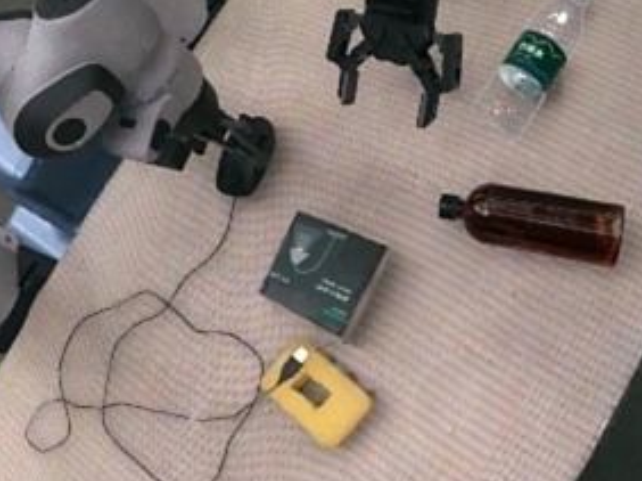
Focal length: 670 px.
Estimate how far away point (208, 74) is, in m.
0.92
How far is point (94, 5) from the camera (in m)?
0.51
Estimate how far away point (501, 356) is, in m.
0.65
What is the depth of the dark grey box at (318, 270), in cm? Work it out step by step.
Actual size: about 11.0 cm
Opposite edges: (278, 250), (370, 297)
Apparent size = sqrt((370 - 278)^2 + (297 - 250)^2) = 103 px
Depth = focal length * actual size / apparent size = 670 * 11.0 / 103 = 71.6 cm
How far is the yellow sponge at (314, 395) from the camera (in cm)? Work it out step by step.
Actual size: about 7.2 cm
Opposite edges: (294, 419), (339, 368)
Apparent size = sqrt((339 - 294)^2 + (419 - 368)^2) = 68 px
Depth = focal length * actual size / apparent size = 670 * 7.2 / 68 = 70.9 cm
